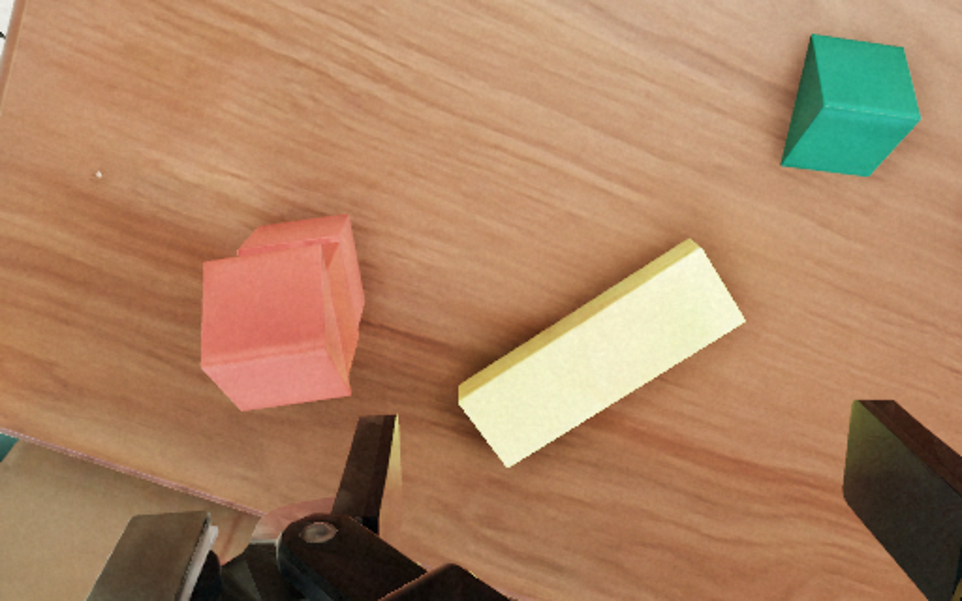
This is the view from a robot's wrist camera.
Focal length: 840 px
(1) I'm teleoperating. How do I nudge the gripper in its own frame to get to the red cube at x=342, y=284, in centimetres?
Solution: 6.3 centimetres left, 1.2 centimetres up and 6.3 centimetres forward
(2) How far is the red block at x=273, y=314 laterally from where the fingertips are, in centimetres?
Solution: 7.4 centimetres left
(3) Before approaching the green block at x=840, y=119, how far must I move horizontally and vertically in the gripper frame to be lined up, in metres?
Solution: 0.078 metres right and 0.054 metres up
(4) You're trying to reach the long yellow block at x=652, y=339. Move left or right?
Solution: right
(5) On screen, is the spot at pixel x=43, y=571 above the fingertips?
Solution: no
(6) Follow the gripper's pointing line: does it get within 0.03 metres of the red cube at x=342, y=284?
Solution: no
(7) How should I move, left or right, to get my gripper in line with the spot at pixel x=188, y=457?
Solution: left
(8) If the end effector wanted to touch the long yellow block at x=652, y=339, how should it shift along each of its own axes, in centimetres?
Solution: 2.9 centimetres right, 1.4 centimetres down and 9.0 centimetres forward
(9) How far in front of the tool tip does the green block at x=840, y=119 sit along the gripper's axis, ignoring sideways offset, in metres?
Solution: 0.087 metres
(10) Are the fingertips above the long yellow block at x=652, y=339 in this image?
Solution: no
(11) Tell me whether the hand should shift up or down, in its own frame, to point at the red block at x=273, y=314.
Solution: up
